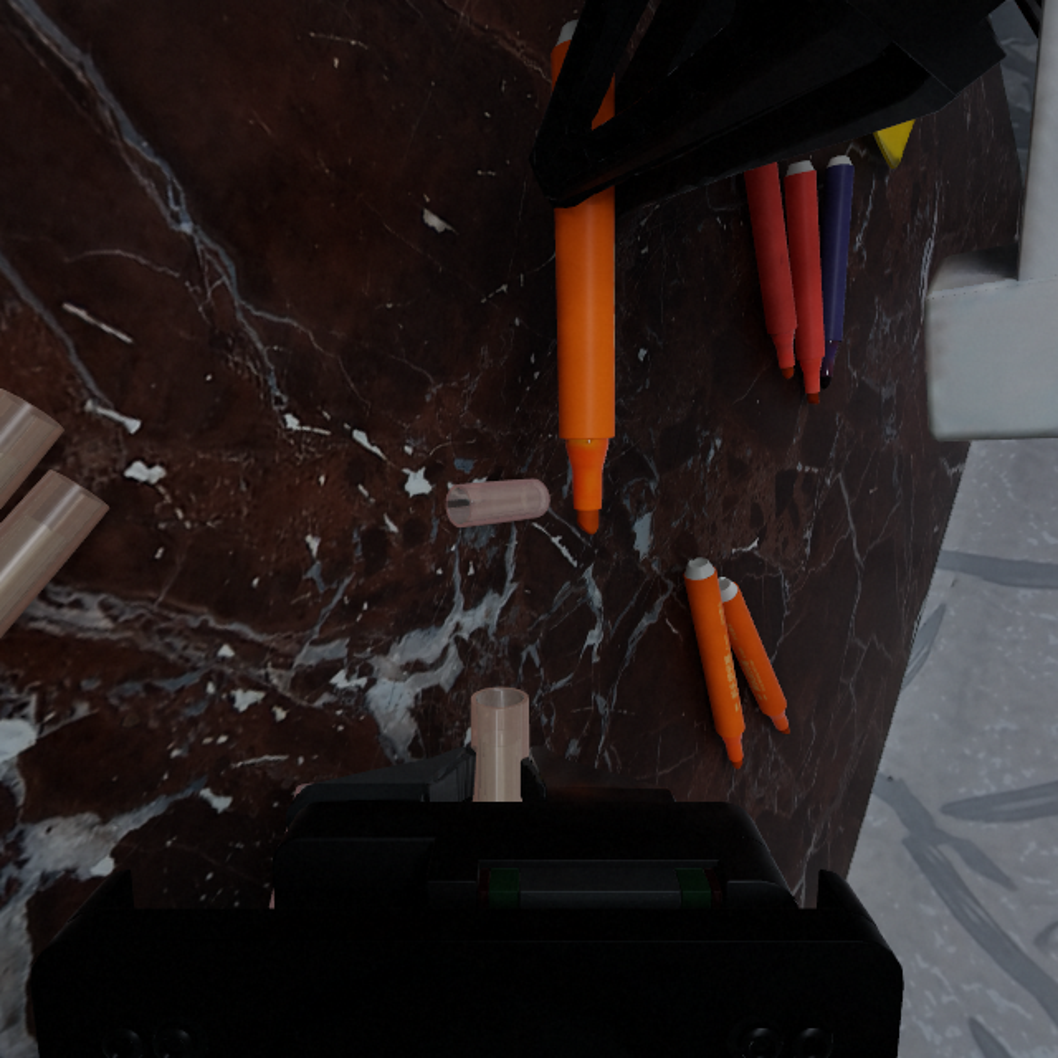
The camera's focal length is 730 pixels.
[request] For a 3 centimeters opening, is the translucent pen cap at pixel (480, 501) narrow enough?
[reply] yes
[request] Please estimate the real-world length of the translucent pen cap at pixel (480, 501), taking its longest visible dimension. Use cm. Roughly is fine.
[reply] 4 centimeters
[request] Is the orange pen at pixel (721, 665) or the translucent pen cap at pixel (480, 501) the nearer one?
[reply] the translucent pen cap
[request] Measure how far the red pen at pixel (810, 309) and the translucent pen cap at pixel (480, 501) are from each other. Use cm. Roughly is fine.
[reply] 25 centimeters
